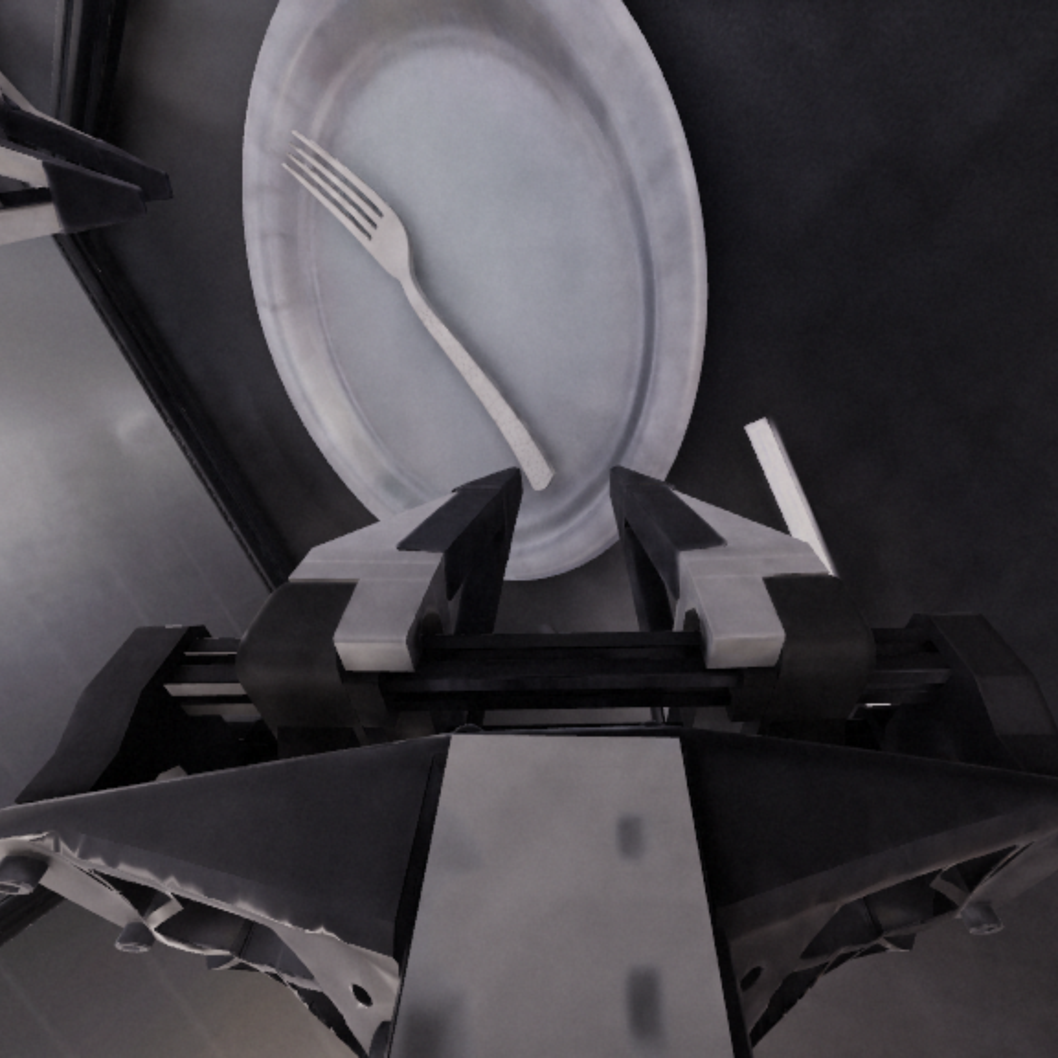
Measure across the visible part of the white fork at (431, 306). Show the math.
Physical size ≈ 17.6 cm
Endpoints: (294, 130), (547, 455)
Size in the image = √((547 − 294)² + (455 − 130)²) = 412 px
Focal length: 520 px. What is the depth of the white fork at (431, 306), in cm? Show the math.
Depth = focal length × physical size / size in the image = 520 × 17.6 / 412 = 22.2 cm
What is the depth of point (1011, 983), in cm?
22.5
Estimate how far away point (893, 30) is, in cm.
13.3
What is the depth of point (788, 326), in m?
0.172
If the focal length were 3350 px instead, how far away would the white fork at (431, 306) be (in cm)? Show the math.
Depth = focal length × physical size / size in the image = 3350 × 17.6 / 412 = 143.1 cm
